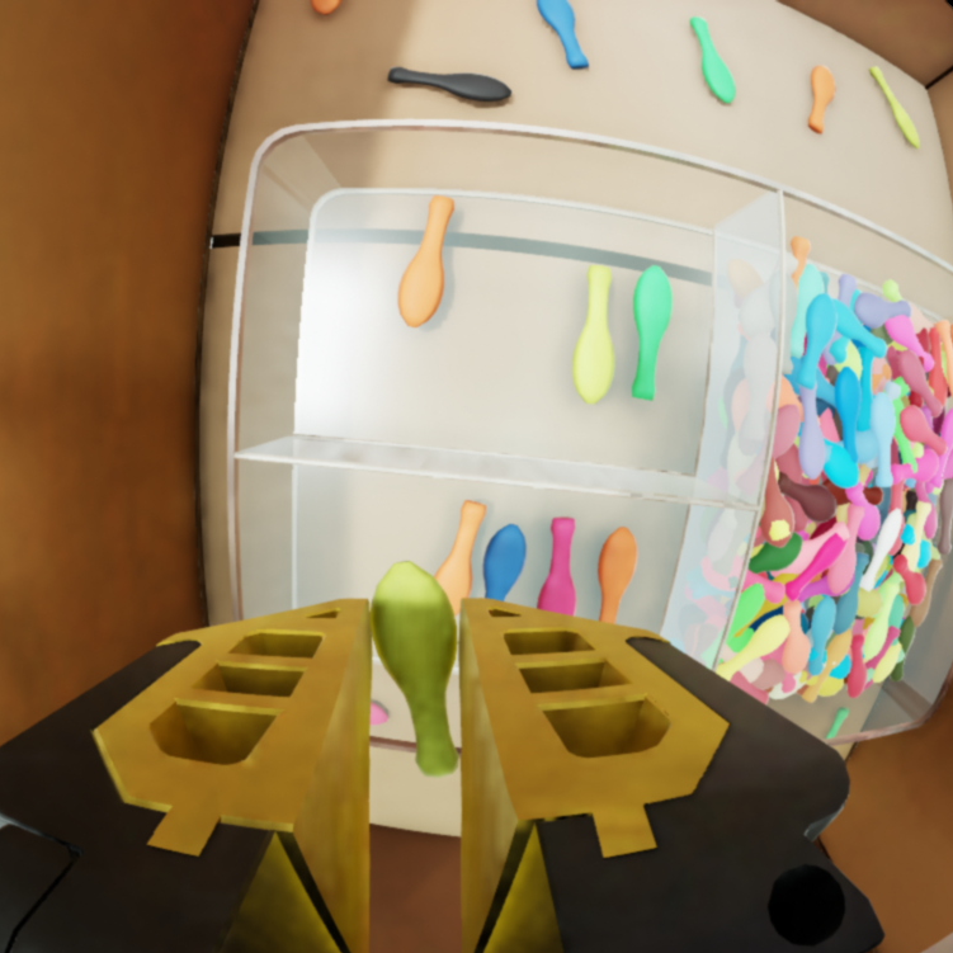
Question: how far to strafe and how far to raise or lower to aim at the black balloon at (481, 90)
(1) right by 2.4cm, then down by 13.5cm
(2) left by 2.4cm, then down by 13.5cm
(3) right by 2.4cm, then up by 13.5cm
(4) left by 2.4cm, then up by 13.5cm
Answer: 3

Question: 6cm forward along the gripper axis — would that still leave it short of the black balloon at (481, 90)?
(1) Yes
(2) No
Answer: 1

